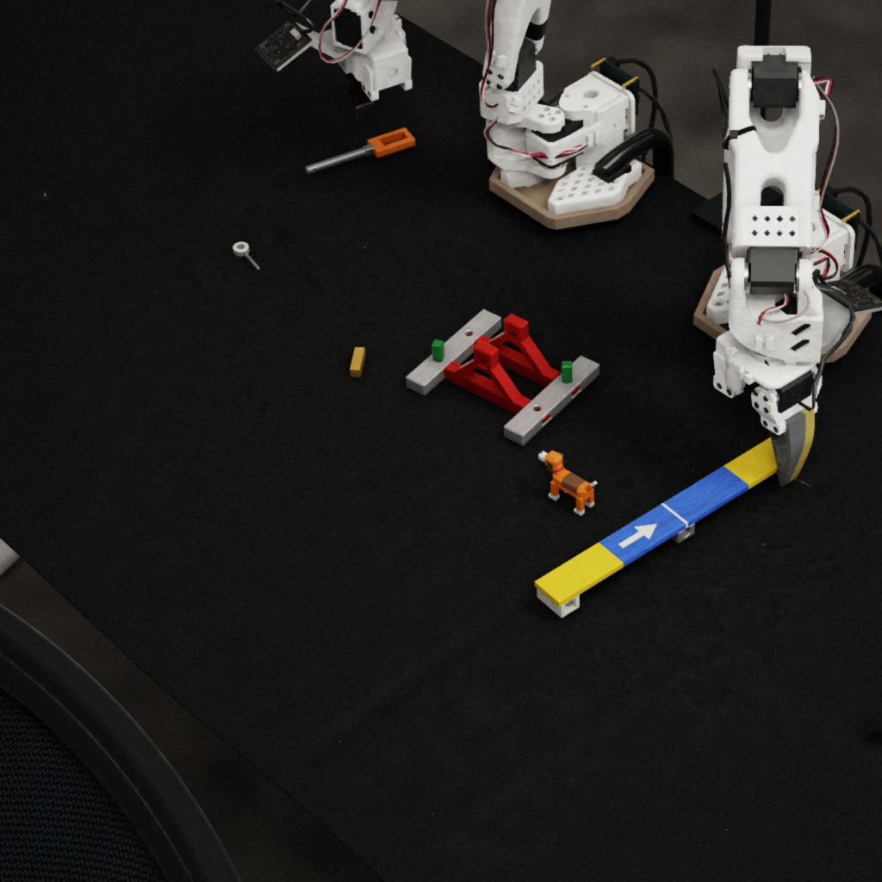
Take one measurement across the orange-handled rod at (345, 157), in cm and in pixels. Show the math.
Physical size ≈ 9.7 cm
Edge pixels: (305, 171), (412, 135)
Size in the image = sqrt((412 - 305)^2 + (171 - 135)^2) = 113 px
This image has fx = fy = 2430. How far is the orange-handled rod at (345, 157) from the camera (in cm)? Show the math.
Depth = focal length * physical size / size in the image = 2430 * 9.7 / 113 = 208.6 cm
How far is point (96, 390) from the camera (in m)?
1.83
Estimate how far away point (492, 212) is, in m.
1.96
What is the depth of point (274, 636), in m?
1.64
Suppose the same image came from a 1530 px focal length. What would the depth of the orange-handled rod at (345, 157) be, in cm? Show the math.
Depth = focal length * physical size / size in the image = 1530 * 9.7 / 113 = 131.3 cm
